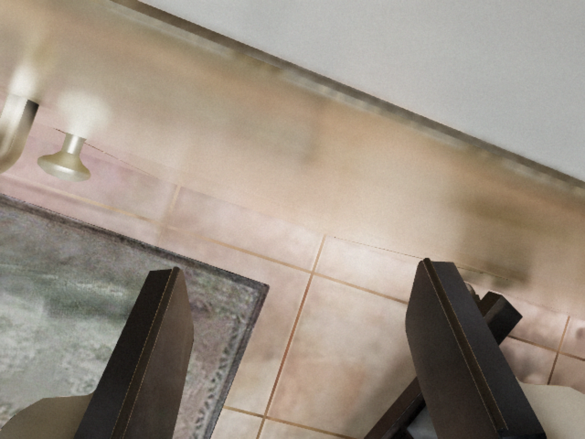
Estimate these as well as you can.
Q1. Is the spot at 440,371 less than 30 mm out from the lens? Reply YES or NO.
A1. NO

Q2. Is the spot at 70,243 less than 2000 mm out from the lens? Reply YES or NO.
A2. YES

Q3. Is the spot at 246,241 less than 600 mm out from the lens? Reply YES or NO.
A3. NO

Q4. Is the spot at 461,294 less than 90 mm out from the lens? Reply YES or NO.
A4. YES

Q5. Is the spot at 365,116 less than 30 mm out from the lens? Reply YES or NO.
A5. NO

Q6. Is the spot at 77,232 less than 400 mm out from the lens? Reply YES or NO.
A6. NO

